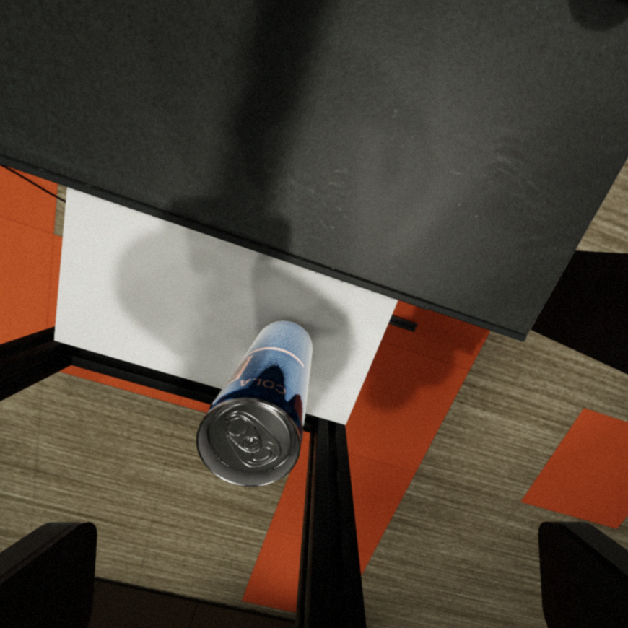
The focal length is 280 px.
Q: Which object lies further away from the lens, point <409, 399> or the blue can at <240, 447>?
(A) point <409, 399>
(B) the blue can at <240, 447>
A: A
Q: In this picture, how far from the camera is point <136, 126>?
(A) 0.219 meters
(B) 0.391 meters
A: A
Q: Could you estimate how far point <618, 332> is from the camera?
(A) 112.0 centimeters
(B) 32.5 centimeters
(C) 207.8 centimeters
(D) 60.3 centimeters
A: B
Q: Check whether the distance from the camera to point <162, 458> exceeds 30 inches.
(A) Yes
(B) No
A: A
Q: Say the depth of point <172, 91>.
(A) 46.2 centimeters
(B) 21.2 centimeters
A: B
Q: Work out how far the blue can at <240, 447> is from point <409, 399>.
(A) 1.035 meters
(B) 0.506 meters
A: A
